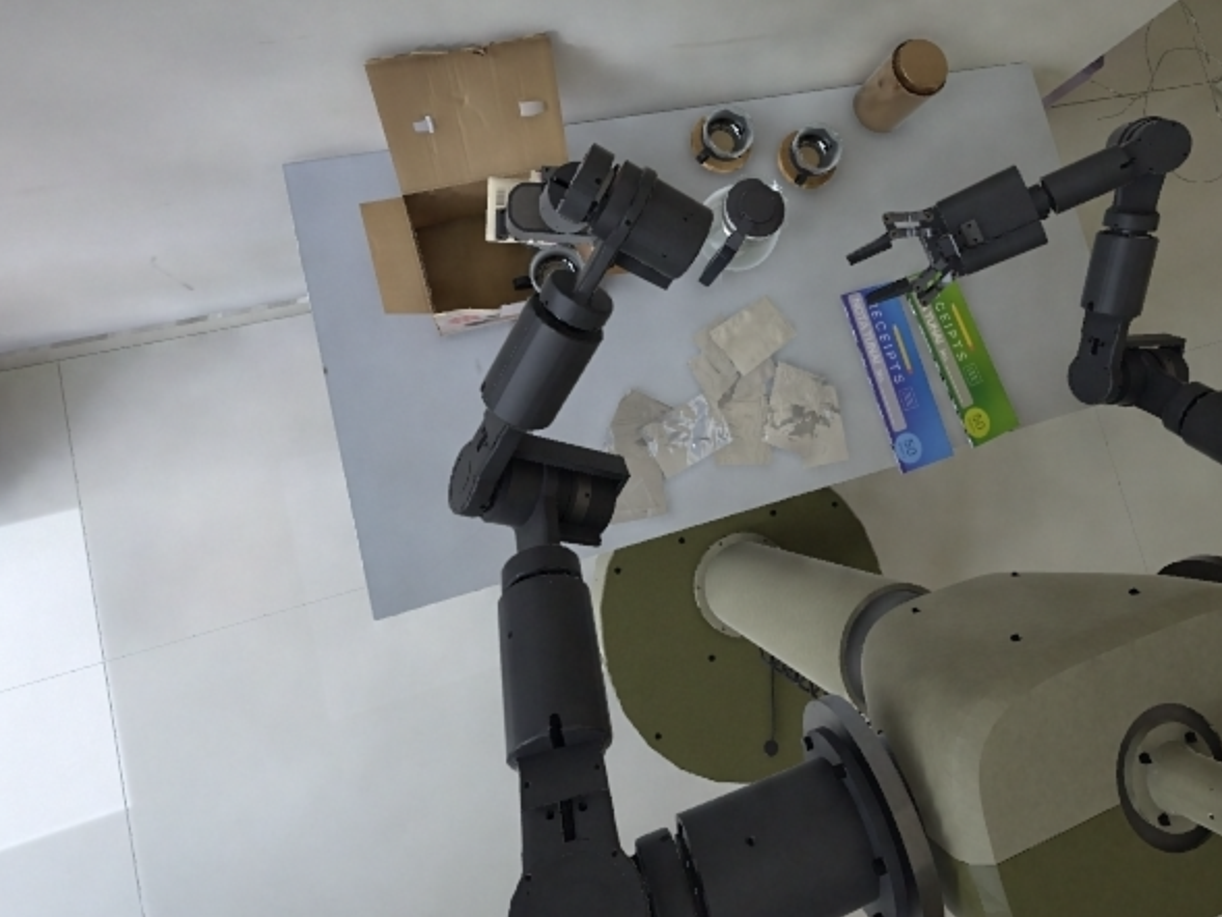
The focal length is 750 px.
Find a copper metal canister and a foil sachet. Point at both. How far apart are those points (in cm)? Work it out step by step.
Copper metal canister: pixel (886, 92), depth: about 111.2 cm
Foil sachet: pixel (779, 430), depth: about 108.0 cm
Gap across the image: about 52.5 cm
Depth gap = 111.2 - 108.0 = 3.2 cm
Straight-line distance = sqrt(gap across the image^2 + depth gap^2) = sqrt(52.5^2 + 3.2^2) = 52.6 cm
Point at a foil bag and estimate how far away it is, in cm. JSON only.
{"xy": [768, 330], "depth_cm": 110.3}
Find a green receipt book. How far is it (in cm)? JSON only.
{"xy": [988, 407], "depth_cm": 116.8}
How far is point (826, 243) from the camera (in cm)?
115.2
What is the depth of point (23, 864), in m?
1.370
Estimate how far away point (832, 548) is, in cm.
146.9
